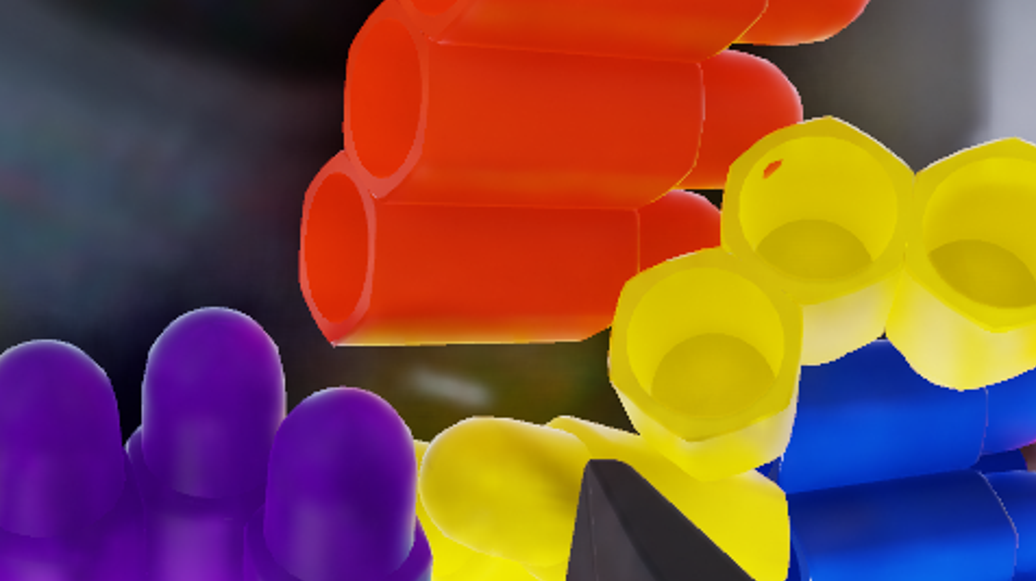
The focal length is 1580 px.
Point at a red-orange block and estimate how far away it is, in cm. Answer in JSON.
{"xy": [595, 72], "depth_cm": 11.8}
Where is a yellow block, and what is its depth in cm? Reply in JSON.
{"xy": [808, 246], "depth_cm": 14.5}
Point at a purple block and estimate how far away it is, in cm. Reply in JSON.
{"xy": [273, 510], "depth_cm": 12.2}
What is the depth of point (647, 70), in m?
0.12
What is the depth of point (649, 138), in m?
0.12
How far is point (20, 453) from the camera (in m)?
0.12
